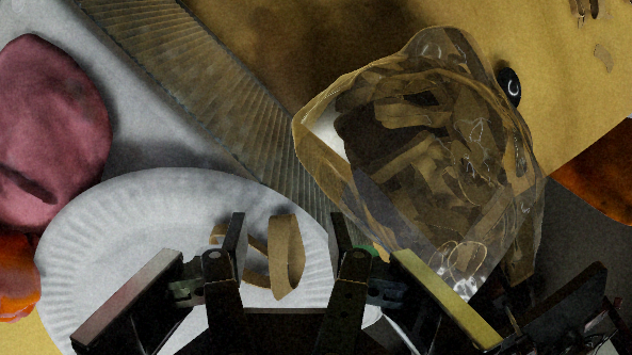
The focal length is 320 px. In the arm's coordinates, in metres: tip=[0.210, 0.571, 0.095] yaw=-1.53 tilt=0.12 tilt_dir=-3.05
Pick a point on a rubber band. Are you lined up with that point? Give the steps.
Rubber band: pixel (291, 254)
Going straight down, the gripper lands at: (287, 222)
Gap right in the picture: about 0.002 m
Gap up in the picture: about -0.024 m
Picture right, in the arm's axes = (cos(yaw), sin(yaw)) = (cos(-1.53), sin(-1.53)) = (0.041, -0.999)
Picture up, in the arm's axes = (-sin(yaw), cos(yaw)) = (0.999, 0.041)
Move = gap right * picture right + gap up * picture up = 0.002 * (0.041, -0.999) + (-0.024) * (0.999, 0.041) = (-0.024, -0.003) m
Goal = tip + move = (0.210, 0.571) + (-0.024, -0.003) = (0.186, 0.568) m
Length of the move = sqrt((-0.024)^2 + (-0.003)^2) = 0.024 m
Lined up (within 0.02 m)? 0.024 >= 0.02, so no
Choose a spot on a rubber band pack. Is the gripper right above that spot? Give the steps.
Rubber band pack: pixel (395, 157)
Going straight down, the gripper lands at: (287, 222)
Gap right in the picture: about 0.062 m
Gap up in the picture: about 0.031 m
Picture right, in the arm's axes = (cos(yaw), sin(yaw)) = (cos(-1.53), sin(-1.53)) = (0.041, -0.999)
Picture up, in the arm's axes = (-sin(yaw), cos(yaw)) = (0.999, 0.041)
Move = gap right * picture right + gap up * picture up = 0.062 * (0.041, -0.999) + 0.031 * (0.999, 0.041) = (0.034, -0.061) m
Goal = tip + move = (0.210, 0.571) + (0.034, -0.061) = (0.244, 0.510) m
Length of the move = sqrt(0.034^2 + (-0.061)^2) = 0.070 m
Lined up (within 0.02 m)? 0.070 >= 0.02, so no
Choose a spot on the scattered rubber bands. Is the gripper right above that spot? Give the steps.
Scattered rubber bands: pixel (598, 13)
Going straight down, the gripper lands at: (287, 222)
Gap right in the picture: about 0.373 m
Gap up in the picture: about 0.184 m
Picture right, in the arm's axes = (cos(yaw), sin(yaw)) = (cos(-1.53), sin(-1.53)) = (0.041, -0.999)
Picture up, in the arm's axes = (-sin(yaw), cos(yaw)) = (0.999, 0.041)
Move = gap right * picture right + gap up * picture up = 0.373 * (0.041, -0.999) + 0.184 * (0.999, 0.041) = (0.199, -0.365) m
Goal = tip + move = (0.210, 0.571) + (0.199, -0.365) = (0.409, 0.206) m
Length of the move = sqrt(0.199^2 + (-0.365)^2) = 0.416 m
Lined up (within 0.02 m)? 0.416 >= 0.02, so no
